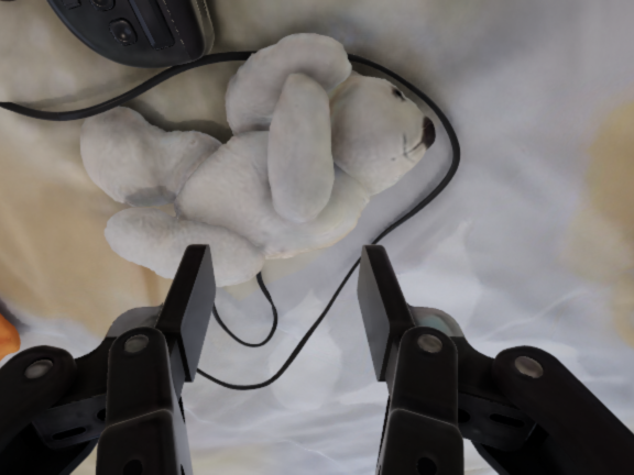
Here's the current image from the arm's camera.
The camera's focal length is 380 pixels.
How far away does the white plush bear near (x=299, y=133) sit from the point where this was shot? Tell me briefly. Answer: Looks like 6.4 in.
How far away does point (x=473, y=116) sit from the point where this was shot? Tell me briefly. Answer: Looks like 10.1 in.
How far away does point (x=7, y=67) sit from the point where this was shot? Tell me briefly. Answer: Looks like 7.5 in.
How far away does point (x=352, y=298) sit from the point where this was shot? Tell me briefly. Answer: Looks like 14.2 in.
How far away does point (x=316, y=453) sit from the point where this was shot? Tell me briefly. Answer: Looks like 25.6 in.
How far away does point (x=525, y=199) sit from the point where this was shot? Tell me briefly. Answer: Looks like 12.0 in.
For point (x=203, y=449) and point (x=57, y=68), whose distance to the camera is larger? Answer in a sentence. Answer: My answer is point (x=203, y=449).
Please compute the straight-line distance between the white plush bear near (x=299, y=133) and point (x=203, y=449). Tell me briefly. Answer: Approximately 21.9 in.
